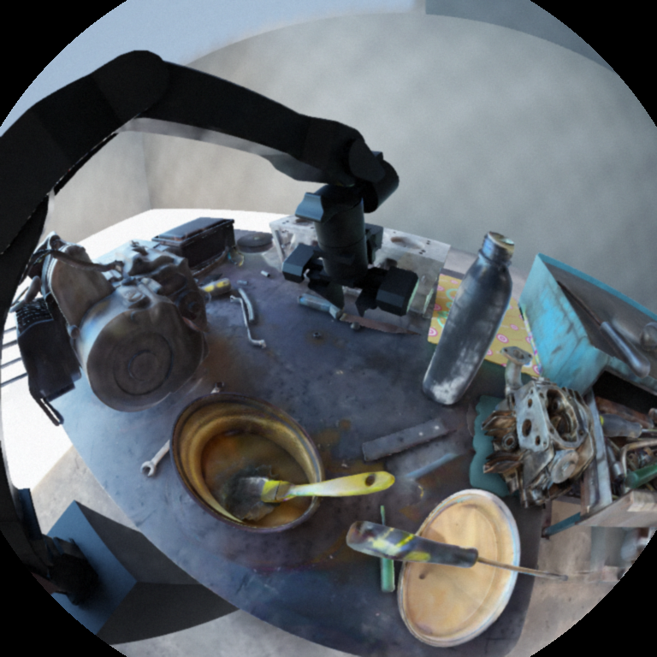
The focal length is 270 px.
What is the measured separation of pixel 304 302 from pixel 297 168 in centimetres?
31.9

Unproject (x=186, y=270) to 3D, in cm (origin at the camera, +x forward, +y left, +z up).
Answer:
(33.2, 19.9, 8.1)

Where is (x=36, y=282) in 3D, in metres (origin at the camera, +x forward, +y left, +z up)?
(0.158, 0.316, 0.050)

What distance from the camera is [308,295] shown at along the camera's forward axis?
0.512m

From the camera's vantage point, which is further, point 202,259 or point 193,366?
point 202,259

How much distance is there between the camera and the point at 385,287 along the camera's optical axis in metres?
0.311

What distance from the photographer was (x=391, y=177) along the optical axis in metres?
0.281

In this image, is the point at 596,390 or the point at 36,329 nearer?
the point at 36,329

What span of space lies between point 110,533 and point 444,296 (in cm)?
73.9

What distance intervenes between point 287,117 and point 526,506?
41.2 cm

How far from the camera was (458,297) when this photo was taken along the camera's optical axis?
26.2 cm

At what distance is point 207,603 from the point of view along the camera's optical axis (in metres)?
0.268

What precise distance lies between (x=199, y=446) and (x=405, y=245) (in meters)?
0.471

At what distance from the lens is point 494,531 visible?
187 millimetres

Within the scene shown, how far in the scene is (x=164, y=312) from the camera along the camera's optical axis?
0.799ft

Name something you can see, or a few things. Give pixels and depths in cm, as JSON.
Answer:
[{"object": "yellow brush", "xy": [249, 485], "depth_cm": 22.2}, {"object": "brown round tin", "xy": [225, 442], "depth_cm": 27.3}, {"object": "metal bottle", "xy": [471, 299], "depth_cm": 24.6}, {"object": "flat metal strip", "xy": [416, 437], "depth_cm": 29.0}]

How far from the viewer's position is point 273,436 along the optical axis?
0.274 metres

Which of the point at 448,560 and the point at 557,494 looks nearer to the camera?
the point at 448,560
